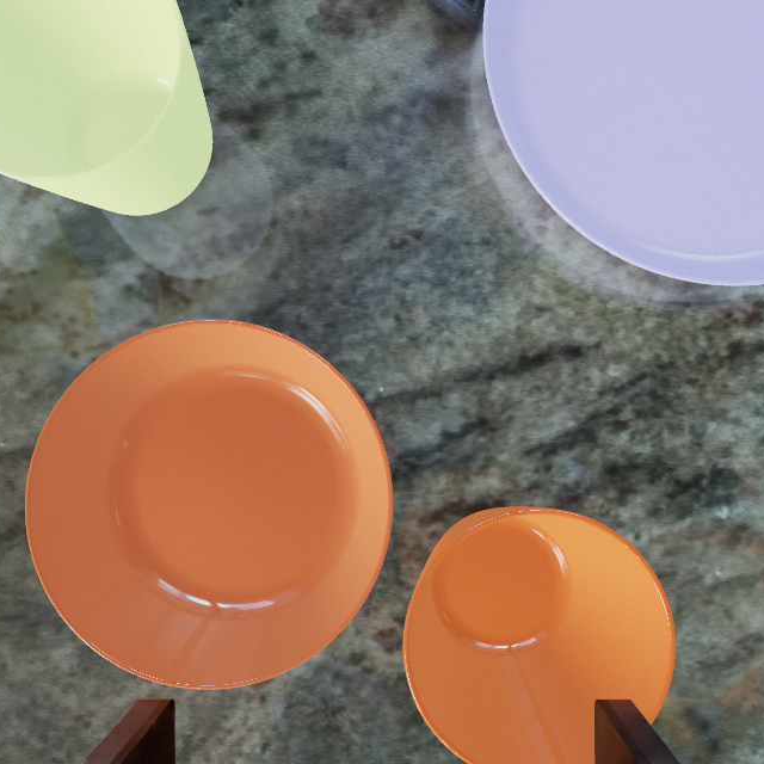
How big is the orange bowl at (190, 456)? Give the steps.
True span ≈ 12.2 cm
Edges: (208, 319), (208, 689)
Apparent span = 689 − 319 = 370 px
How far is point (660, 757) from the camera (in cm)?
13.4
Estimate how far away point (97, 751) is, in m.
0.136
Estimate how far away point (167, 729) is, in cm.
15.6
